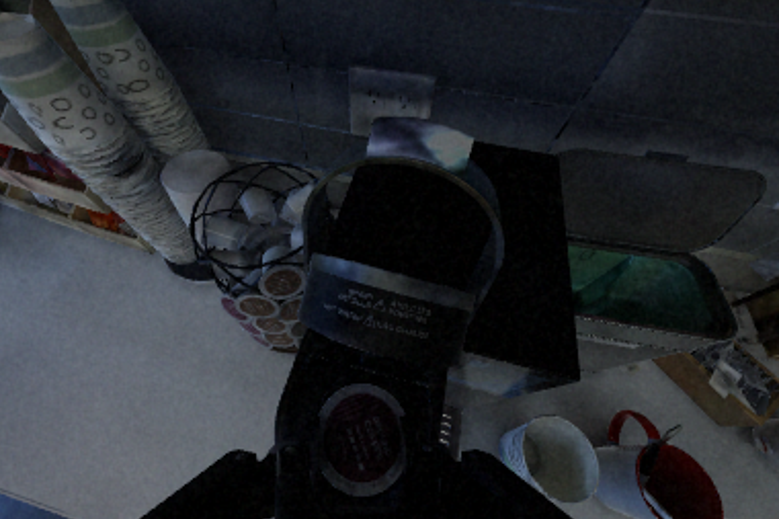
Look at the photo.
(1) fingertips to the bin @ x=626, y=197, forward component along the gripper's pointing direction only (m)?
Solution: 0.174 m
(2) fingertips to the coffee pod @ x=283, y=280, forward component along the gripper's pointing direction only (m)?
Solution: 0.151 m
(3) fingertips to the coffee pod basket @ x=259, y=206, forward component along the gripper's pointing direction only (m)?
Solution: 0.225 m
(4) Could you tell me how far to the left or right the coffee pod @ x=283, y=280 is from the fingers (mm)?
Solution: left 88 mm
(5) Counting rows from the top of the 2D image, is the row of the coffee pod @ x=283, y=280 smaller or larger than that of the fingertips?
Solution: smaller
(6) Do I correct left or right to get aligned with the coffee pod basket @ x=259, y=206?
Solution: left
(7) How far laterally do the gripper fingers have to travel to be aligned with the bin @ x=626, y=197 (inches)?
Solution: right 12.3 in
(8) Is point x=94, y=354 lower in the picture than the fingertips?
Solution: no
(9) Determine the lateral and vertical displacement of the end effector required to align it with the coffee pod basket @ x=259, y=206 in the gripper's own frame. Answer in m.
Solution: left 0.144 m; up 0.186 m
